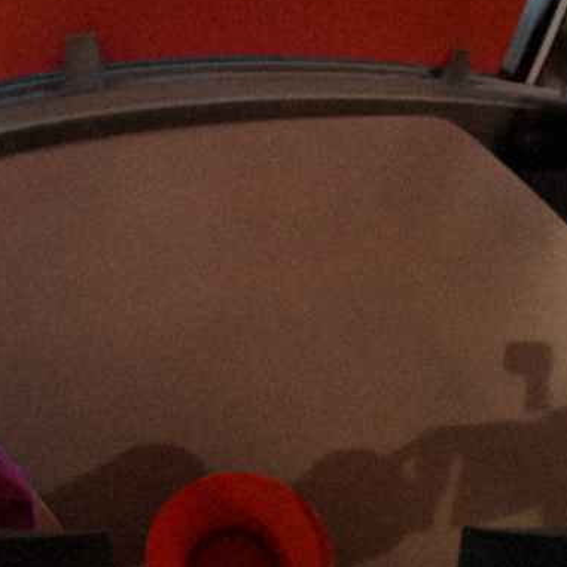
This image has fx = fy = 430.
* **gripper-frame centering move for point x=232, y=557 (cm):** left: 3.5, down: 7.6
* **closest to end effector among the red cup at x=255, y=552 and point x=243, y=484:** point x=243, y=484
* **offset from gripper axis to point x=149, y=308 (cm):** left: 11.4, up: 7.2
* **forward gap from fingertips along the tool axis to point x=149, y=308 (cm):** 22.3
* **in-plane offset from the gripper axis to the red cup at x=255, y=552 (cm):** left: 2.3, down: 7.4
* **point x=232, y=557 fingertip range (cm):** 15.5
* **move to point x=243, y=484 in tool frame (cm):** left: 2.2, down: 1.2, forward: 9.1
